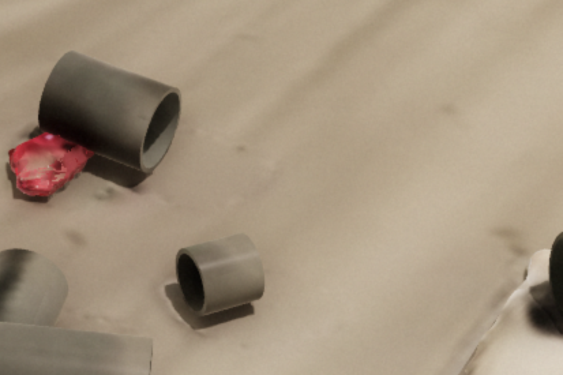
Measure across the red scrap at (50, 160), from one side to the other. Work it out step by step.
True span ≈ 2.1 cm
Opposite edges: (38, 136), (63, 185)
Span in pixels = √((63 - 38)² + (185 - 136)²) = 55 px
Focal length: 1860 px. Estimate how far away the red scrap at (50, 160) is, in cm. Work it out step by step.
Distance from the camera = focal length × true span / span in pixels = 1860 × 2.1 / 55 = 71.0 cm
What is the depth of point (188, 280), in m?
0.653
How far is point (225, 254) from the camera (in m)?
0.636
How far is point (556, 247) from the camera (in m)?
0.644
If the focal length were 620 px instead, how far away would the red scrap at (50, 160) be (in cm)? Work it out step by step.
Distance from the camera = focal length × true span / span in pixels = 620 × 2.1 / 55 = 23.7 cm
